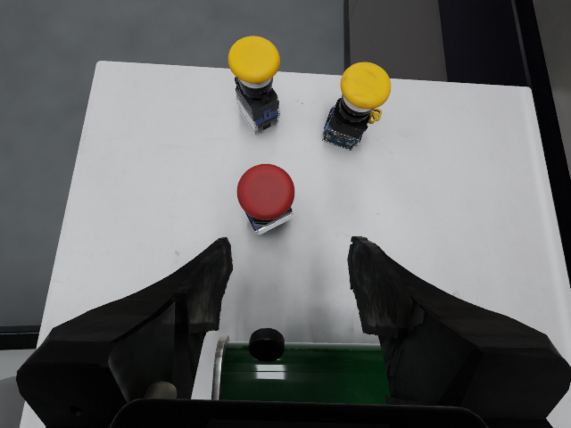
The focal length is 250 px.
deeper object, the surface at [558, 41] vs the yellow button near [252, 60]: The surface at [558, 41]
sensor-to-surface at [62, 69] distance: 1.063 meters
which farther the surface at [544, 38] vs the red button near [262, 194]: The surface at [544, 38]
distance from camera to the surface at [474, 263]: 0.232 meters
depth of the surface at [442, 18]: 0.447 meters
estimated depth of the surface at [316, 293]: 0.219 meters
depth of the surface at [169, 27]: 1.136 meters
